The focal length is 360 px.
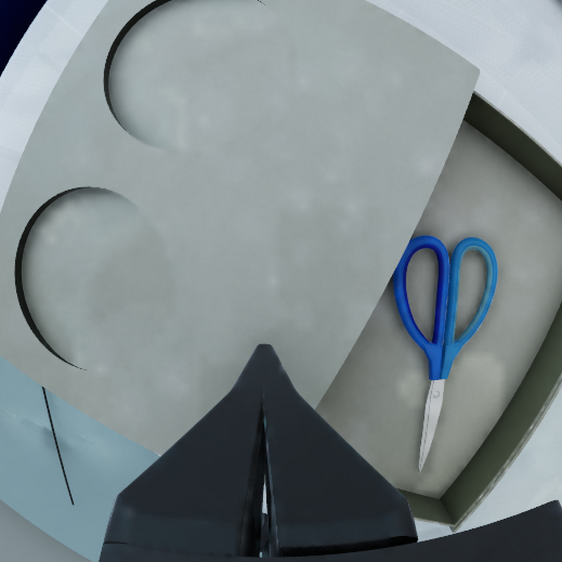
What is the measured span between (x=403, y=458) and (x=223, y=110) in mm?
226

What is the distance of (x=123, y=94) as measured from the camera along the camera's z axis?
0.444 feet

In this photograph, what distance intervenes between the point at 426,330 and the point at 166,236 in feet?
0.487

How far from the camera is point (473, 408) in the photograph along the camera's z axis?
203 mm

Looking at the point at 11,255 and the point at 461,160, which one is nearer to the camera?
the point at 11,255

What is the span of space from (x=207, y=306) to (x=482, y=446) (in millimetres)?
212

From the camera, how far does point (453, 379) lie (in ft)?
0.652

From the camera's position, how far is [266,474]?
9.0 cm

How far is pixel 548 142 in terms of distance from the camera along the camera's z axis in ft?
0.600

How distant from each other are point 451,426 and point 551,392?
0.071 meters

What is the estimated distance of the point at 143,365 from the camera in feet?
0.487

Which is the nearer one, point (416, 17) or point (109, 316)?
point (109, 316)

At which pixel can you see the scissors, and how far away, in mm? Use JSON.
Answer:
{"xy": [446, 342], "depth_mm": 189}

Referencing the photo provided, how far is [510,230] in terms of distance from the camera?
0.186 metres

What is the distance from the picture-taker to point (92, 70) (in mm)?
128

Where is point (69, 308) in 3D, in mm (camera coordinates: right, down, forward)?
(-98, 13, 146)

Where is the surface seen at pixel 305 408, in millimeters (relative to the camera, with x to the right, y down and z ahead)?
(5, 27, 71)

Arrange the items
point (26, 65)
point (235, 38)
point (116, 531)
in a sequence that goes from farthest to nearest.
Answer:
point (26, 65) > point (235, 38) > point (116, 531)
